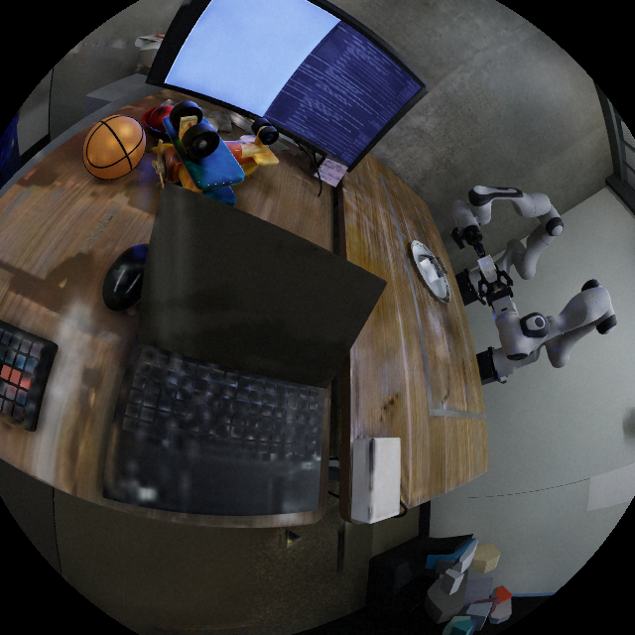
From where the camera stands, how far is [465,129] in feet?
2.978

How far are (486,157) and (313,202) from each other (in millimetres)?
1237

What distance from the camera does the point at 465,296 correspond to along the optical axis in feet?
4.173

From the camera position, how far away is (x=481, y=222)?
851mm

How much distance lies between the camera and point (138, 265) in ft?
0.889

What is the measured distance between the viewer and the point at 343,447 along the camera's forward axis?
377 mm

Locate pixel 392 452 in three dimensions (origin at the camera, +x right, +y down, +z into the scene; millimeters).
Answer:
(120, 217, 350)

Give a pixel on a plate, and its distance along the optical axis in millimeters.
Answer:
(437, 288), 845 millimeters

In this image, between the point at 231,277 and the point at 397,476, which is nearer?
the point at 231,277

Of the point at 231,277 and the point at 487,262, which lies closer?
the point at 231,277

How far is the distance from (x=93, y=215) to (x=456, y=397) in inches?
37.98

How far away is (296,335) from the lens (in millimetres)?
342

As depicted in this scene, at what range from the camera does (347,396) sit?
1.359 ft

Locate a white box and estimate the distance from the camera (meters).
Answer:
[374,502], 0.293 meters

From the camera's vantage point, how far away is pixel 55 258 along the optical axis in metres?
0.215

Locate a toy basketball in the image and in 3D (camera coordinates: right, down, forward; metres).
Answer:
(117,137), at (-0.311, -0.280, 0.228)

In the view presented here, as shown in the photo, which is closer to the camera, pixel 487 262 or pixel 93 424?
pixel 93 424

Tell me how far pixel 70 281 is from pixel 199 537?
1138 millimetres

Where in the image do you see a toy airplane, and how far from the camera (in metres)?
[206, 170], 0.338 metres

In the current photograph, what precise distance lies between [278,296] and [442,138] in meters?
1.362

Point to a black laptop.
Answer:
(237,324)

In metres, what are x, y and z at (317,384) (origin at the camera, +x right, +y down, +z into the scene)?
(0.001, 0.108, 0.397)
